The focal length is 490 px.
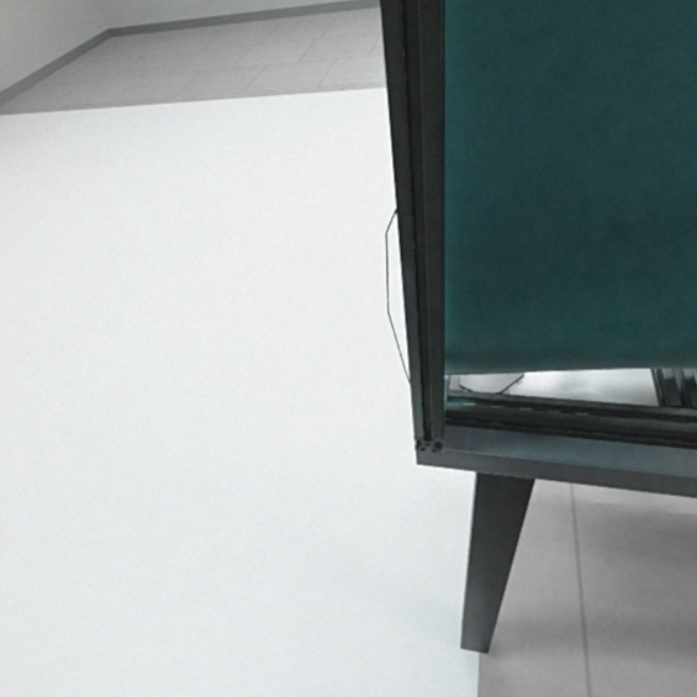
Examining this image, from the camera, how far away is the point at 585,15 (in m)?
0.18

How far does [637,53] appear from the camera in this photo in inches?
7.25

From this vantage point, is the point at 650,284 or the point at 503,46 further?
the point at 650,284

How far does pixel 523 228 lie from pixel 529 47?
8.2 cm

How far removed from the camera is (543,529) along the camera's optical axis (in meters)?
1.02

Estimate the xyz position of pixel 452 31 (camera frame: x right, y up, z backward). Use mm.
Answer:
(40, 121, -191)

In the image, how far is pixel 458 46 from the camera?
0.19 meters

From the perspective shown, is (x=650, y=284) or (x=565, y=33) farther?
(x=650, y=284)

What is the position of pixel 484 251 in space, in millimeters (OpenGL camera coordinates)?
(72, 51, -261)

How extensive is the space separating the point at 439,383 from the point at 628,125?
0.16 m

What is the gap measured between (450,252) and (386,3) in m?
0.13

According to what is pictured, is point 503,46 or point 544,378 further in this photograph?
point 544,378

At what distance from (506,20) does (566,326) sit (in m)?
0.17

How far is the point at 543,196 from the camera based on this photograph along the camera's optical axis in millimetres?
233

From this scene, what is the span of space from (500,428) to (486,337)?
0.09 meters

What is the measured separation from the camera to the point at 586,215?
0.773ft

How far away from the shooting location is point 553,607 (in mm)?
919

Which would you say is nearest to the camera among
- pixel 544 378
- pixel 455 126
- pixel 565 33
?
pixel 565 33

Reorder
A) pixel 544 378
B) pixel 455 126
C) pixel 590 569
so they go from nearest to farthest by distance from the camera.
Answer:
pixel 455 126
pixel 544 378
pixel 590 569

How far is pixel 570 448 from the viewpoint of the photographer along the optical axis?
34.2 centimetres

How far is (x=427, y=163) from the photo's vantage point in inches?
7.84

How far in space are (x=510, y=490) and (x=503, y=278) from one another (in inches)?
9.62

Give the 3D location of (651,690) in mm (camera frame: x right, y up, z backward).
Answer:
(513, -576, -813)
